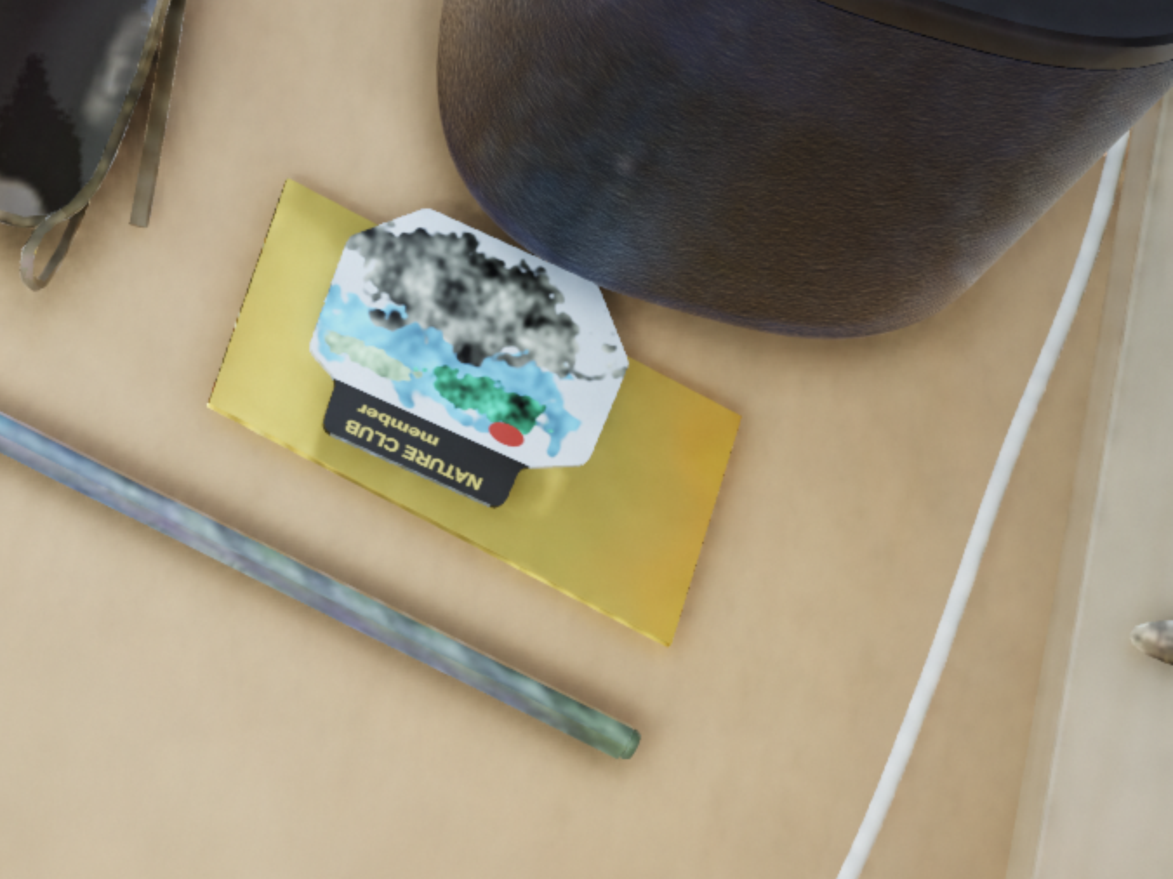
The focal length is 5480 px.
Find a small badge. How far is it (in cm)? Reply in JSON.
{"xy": [485, 388], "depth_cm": 104.4}
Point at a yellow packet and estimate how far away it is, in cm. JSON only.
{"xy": [626, 530], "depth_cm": 104.3}
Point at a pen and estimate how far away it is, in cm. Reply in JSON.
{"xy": [477, 676], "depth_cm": 102.5}
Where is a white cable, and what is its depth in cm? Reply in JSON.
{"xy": [1000, 489], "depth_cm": 106.2}
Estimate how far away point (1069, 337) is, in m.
1.08
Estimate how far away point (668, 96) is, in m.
0.97
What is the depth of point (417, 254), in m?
1.05
